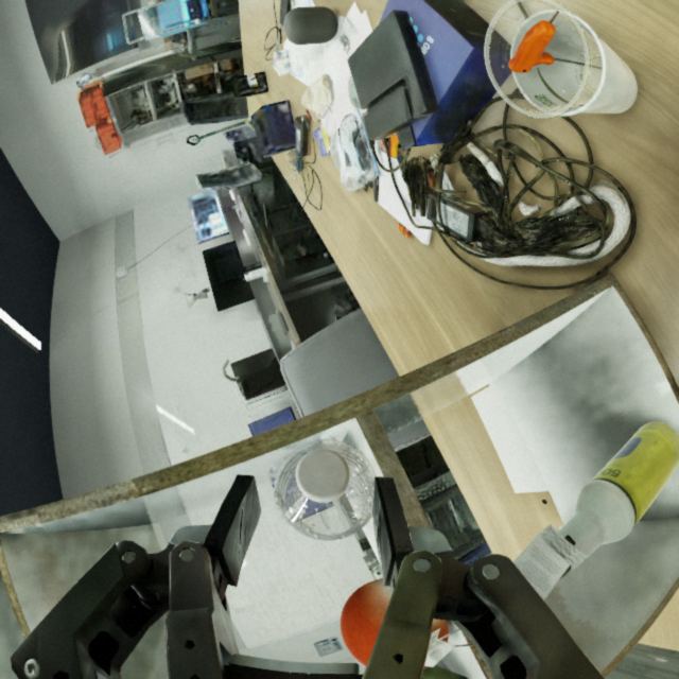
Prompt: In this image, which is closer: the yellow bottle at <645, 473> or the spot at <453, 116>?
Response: yellow bottle at <645, 473>

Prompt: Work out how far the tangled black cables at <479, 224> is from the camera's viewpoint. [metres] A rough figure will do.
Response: 0.43

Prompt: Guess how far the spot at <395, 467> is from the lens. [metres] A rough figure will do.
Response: 0.18

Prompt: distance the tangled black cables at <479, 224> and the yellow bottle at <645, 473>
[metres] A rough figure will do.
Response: 0.37

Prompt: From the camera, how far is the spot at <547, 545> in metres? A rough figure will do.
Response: 0.15

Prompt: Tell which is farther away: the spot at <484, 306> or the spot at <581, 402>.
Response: spot at <484, 306>

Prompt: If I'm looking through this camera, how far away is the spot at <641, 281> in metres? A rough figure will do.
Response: 0.24

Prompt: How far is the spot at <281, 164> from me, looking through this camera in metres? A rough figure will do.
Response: 1.36

